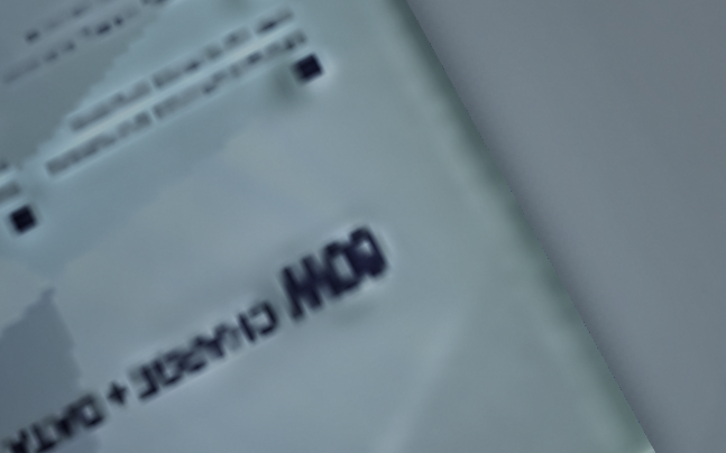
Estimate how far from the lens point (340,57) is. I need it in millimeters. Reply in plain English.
From where the picture was taken, point (340,57) is about 128 millimeters away.
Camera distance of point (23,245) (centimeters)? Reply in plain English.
From where the picture was taken, point (23,245) is about 12.7 centimeters away.
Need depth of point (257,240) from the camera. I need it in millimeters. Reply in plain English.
In this image, the depth of point (257,240) is roughly 126 millimeters.
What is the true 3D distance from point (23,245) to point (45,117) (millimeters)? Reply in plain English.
The Euclidean distance from point (23,245) to point (45,117) measures 17 millimeters.
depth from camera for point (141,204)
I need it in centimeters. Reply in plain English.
Point (141,204) is at a depth of 12.7 centimeters.
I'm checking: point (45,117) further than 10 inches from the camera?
no
